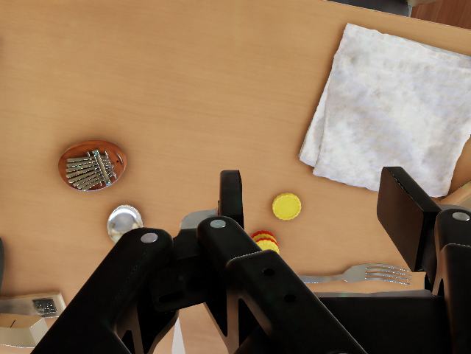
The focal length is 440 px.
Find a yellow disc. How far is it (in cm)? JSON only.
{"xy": [288, 204], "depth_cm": 50.1}
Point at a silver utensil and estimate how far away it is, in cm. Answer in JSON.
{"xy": [356, 271], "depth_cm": 54.1}
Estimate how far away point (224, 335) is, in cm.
11.4
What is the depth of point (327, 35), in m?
0.429
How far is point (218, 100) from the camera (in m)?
0.455
